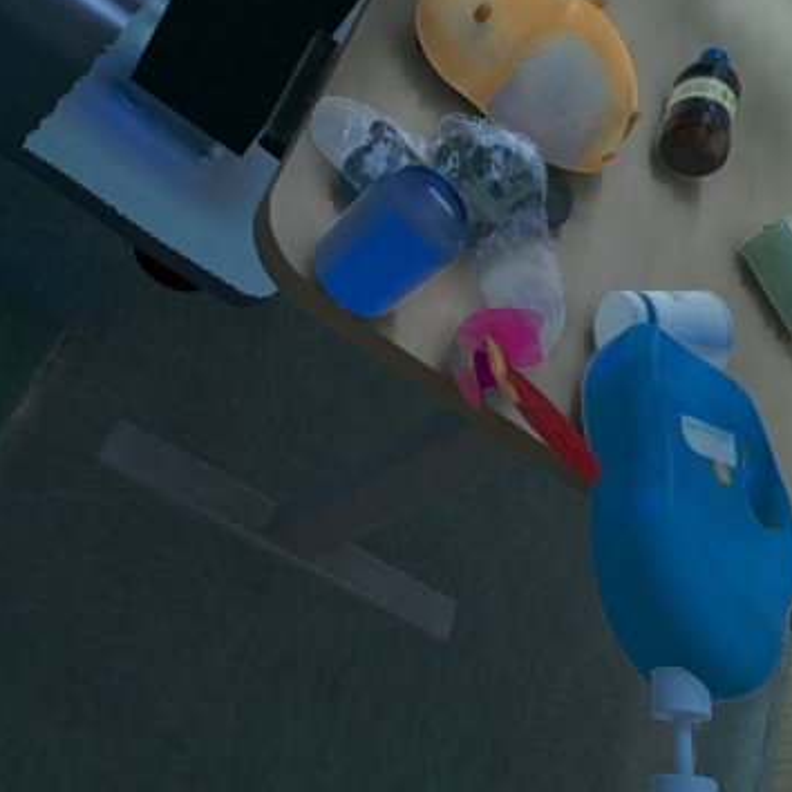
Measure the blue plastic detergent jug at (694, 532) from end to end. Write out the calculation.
Real span ≈ 21.9 cm
Opposite edges: (682, 344), (704, 684)
Span in pixels = sqrt((704 - 682)^2 + (684 - 344)^2) = 341 px
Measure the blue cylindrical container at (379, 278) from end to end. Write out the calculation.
Real span ≈ 9.8 cm
Opposite edges: (335, 299), (451, 183)
Span in pixels = sqrt((451 - 335)^2 + (299 - 183)^2) = 164 px
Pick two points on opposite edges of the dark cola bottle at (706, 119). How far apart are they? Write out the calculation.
Real span ≈ 5.7 cm
Opposite edges: (667, 112), (731, 124)
Span in pixels = sqrt((731 - 667)^2 + (124 - 112)^2) = 65 px
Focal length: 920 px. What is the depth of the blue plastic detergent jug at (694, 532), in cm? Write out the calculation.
Distance = focal length * real span / span in pixels = 920 * 21.9 / 341 = 59.1 cm
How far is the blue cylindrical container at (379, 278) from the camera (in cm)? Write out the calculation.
Distance = focal length * real span / span in pixels = 920 * 9.8 / 164 = 55.0 cm
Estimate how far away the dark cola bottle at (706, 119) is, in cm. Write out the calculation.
Distance = focal length * real span / span in pixels = 920 * 5.7 / 65 = 80.7 cm
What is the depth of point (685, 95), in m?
0.84
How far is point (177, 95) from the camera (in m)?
0.97
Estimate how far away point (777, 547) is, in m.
0.60
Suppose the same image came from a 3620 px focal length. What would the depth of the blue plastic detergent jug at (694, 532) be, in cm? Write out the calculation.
Distance = focal length * real span / span in pixels = 3620 * 21.9 / 341 = 232.5 cm
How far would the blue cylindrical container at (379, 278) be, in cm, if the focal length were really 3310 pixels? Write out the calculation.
Distance = focal length * real span / span in pixels = 3310 * 9.8 / 164 = 197.8 cm
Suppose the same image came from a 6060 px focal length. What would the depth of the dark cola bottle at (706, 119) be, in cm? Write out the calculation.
Distance = focal length * real span / span in pixels = 6060 * 5.7 / 65 = 531.4 cm
